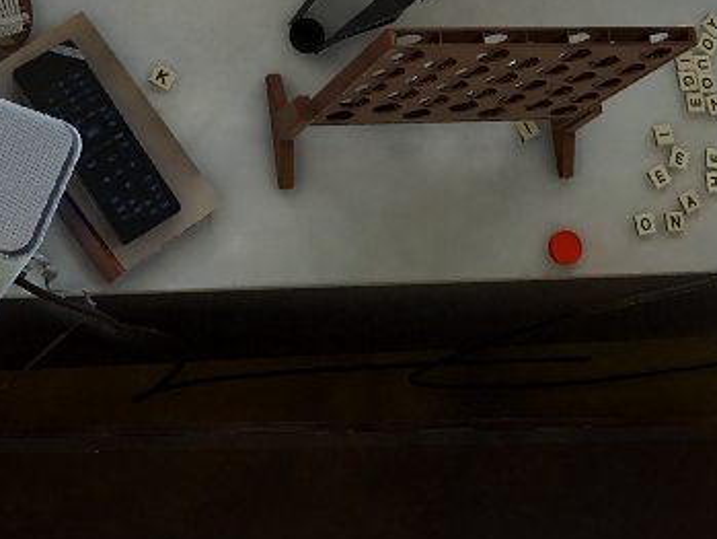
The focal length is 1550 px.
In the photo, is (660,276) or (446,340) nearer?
(660,276)

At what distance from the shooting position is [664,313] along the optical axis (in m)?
1.744

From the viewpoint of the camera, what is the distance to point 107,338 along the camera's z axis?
60.36 inches

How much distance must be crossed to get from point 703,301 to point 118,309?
65.9cm

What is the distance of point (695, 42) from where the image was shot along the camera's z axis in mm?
1171

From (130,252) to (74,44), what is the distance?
0.549 feet

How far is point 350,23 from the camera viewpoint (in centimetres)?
129.4

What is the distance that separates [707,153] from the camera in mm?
1446

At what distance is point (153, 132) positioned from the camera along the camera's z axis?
124.3 cm

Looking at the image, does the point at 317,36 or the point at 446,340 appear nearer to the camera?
the point at 317,36

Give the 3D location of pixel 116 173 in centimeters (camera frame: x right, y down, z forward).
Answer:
(-18.8, -7.4, 120.1)

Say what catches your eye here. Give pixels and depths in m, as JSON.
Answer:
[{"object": "black remote", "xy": [111, 175], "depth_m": 1.200}, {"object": "brown game rack", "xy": [457, 48], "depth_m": 1.108}, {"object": "brown kalimba", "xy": [1, 15], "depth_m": 1.226}]

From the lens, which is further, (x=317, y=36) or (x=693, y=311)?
(x=693, y=311)

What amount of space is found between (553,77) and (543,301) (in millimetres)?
393

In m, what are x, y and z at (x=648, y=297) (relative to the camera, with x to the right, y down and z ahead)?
(0.263, 0.025, 1.410)

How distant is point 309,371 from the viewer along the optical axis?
1.924 m

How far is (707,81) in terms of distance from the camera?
1.461 meters

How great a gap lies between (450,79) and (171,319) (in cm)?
41.2
